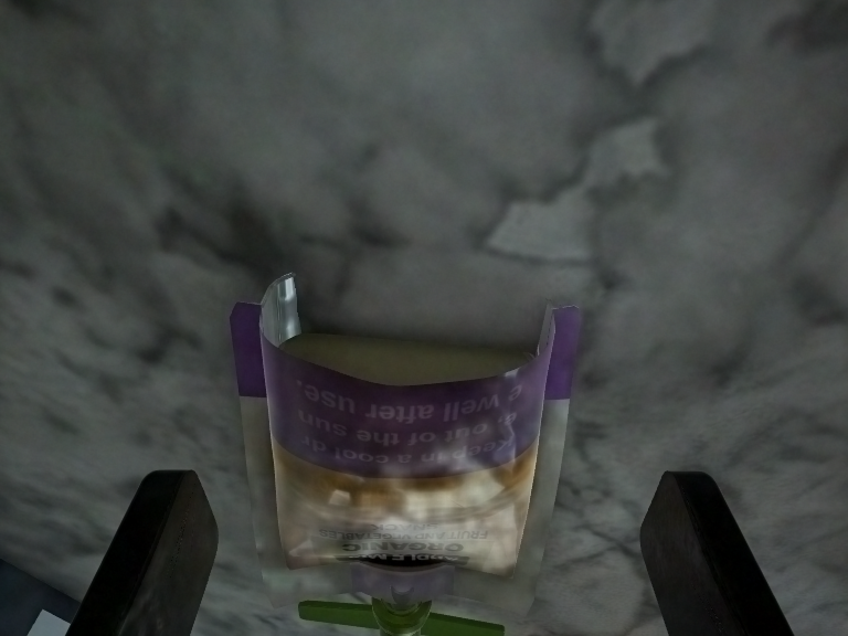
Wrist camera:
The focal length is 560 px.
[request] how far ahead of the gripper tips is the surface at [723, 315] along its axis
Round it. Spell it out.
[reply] Two centimetres
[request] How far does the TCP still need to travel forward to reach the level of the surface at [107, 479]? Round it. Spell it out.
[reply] Three centimetres
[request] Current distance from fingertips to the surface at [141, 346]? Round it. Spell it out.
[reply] Seven centimetres
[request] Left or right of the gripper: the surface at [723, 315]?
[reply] Right
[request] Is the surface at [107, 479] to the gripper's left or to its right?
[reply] Left
